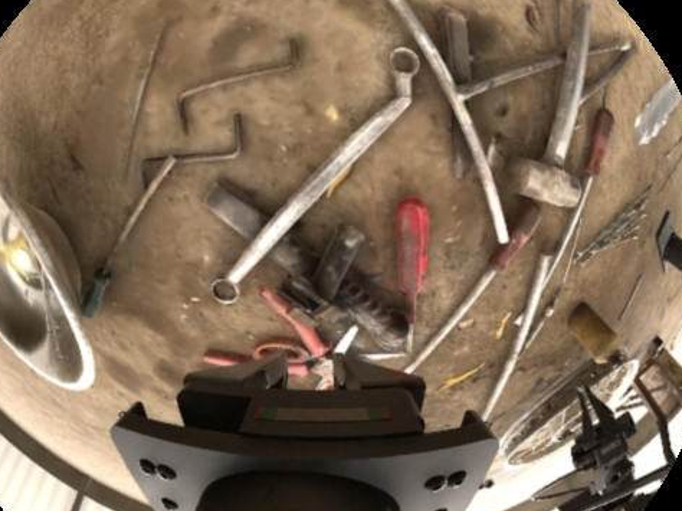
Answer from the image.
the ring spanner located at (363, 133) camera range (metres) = 0.190
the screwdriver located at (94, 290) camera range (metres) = 0.253
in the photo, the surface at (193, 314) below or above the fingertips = above
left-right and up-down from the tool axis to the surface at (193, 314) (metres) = left: 0.146 and down: 0.021
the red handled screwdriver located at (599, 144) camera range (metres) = 0.173
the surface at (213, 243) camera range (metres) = 0.253
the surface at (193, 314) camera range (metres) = 0.297
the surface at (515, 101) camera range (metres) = 0.184
